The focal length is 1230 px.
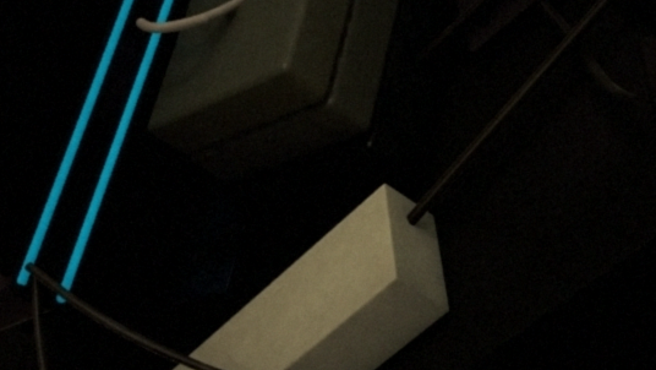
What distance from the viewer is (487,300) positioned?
0.530m

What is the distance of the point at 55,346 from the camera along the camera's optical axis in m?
0.820

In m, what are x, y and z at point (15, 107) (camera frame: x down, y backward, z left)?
(-0.036, -0.584, 0.145)

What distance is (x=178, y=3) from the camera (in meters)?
0.890

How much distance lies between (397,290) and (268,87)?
0.115m

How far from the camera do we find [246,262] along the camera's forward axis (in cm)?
69.3

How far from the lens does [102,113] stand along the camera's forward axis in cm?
62.7

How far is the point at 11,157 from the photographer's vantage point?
58.3 cm

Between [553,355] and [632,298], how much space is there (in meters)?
0.073

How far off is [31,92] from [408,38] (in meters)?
0.185

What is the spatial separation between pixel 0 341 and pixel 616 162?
52.9 centimetres

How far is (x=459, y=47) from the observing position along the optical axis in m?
0.639

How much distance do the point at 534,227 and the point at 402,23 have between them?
14.4 centimetres

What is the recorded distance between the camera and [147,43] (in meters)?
0.654

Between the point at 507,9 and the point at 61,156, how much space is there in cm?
22.9

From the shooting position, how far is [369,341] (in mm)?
549

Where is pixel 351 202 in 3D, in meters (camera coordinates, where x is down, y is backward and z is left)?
(0.009, -0.636, -0.012)

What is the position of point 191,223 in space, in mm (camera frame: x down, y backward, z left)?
(23, -740, 81)
